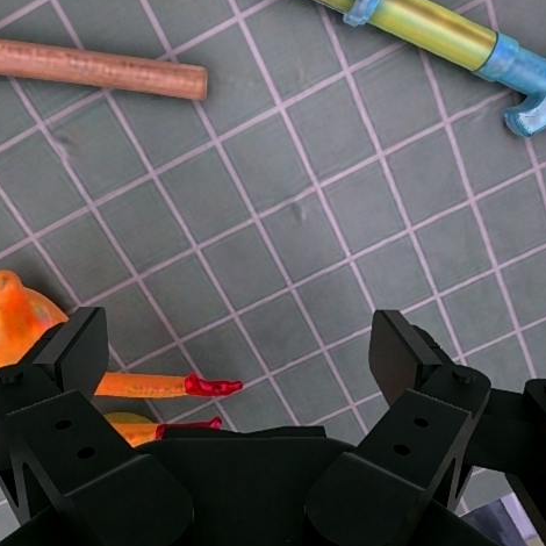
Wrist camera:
Relative to the camera, the spot at pixel column 185, row 458 sits at a depth of 79 mm.
From the lens, the spot at pixel column 216, row 234 is about 260 mm away.
In this image, the depth of the spot at pixel column 195, row 91 is roughly 221 mm.
Looking through the camera, the spot at pixel column 393, row 280 is about 278 mm away.
Judging by eye, the spot at pixel column 97, row 158 is 242 mm from the camera.
